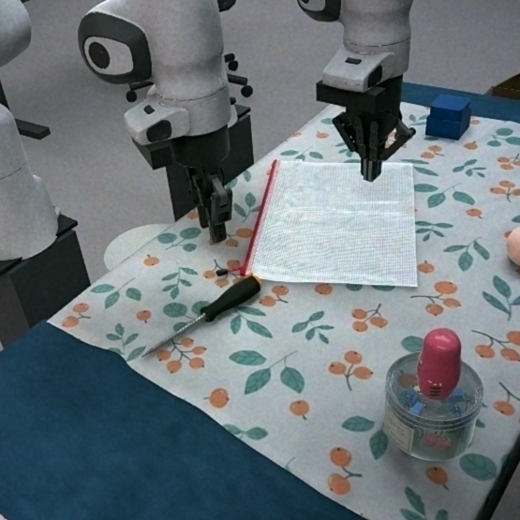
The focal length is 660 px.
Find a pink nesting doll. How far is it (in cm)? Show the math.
Pixel: (440, 376)
Opposite edges: (417, 363), (460, 365)
Size in the image = sqrt((460 - 417)^2 + (365 - 363)^2) = 43 px
Real size ≈ 4.1 cm
Depth = focal length * real size / size in the image = 660 * 4.1 / 43 = 62.9 cm
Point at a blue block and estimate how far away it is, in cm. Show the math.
Pixel: (444, 107)
Opposite edges: (445, 138), (452, 95)
Size in the image = sqrt((452 - 445)^2 + (138 - 95)^2) = 44 px
Real size ≈ 8.2 cm
Depth = focal length * real size / size in the image = 660 * 8.2 / 44 = 123.0 cm
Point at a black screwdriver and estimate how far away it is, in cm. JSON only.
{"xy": [220, 305], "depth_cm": 89.2}
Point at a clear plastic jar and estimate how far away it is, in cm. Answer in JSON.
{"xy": [454, 438], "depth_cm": 66.6}
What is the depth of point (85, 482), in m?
0.720
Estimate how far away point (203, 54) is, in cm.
73.8
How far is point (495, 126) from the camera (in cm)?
123.5
